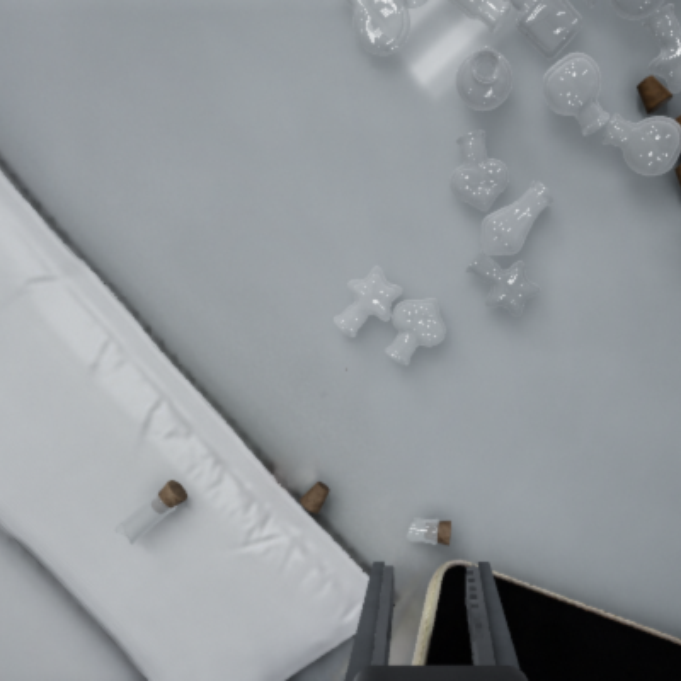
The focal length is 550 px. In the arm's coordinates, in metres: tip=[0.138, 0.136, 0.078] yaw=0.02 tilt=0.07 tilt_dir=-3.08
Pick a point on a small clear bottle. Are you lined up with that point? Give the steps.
Small clear bottle: pixel (646, 157)
Spot straight below the gripper: (436, 529)
Offset right in the image ≈ 0.066 m
Offset up in the image ≈ 0.132 m
Image right, in the arm's axes = (cos(yaw), sin(yaw)) = (cos(0.02), sin(0.02)) = (1.000, 0.020)
Image up, in the arm's axes = (-sin(yaw), cos(yaw)) = (-0.020, 1.000)
Move = offset right × image right + offset up × image up = 0.066 × (1.000, 0.020) + 0.132 × (-0.020, 1.000) = (0.063, 0.133) m
Target = tip + move = (0.138, 0.136) + (0.063, 0.133) = (0.201, 0.269) m
Length of the move = √(0.063² + 0.133²) = 0.147 m
Lined up (within 0.02 m)? 0.147 ≥ 0.02, so no
